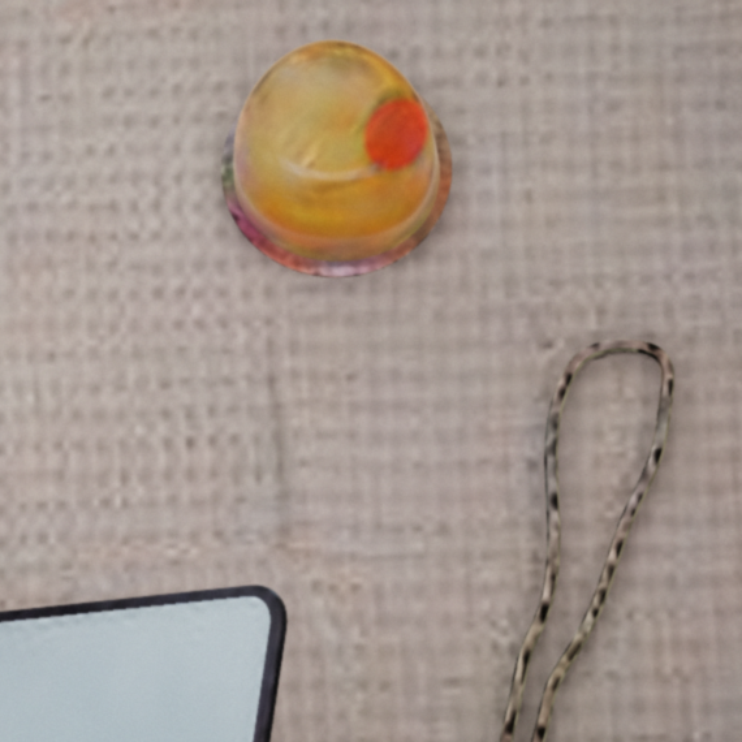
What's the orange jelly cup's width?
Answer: 0.08m
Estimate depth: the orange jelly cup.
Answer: 1.83m
